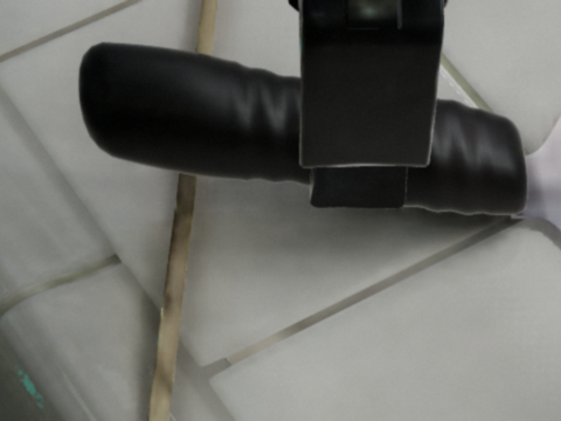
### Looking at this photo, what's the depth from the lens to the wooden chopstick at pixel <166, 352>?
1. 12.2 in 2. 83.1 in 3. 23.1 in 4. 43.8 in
3

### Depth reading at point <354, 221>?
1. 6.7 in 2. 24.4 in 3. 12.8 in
2

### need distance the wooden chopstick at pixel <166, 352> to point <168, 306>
0.5 in

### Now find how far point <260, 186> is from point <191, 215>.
0.9 in

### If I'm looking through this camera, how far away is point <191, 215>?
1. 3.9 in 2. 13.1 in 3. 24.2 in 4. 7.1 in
3

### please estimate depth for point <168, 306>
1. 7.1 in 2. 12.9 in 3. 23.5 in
3

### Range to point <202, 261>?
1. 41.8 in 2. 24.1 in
2

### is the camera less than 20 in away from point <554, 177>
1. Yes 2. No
2

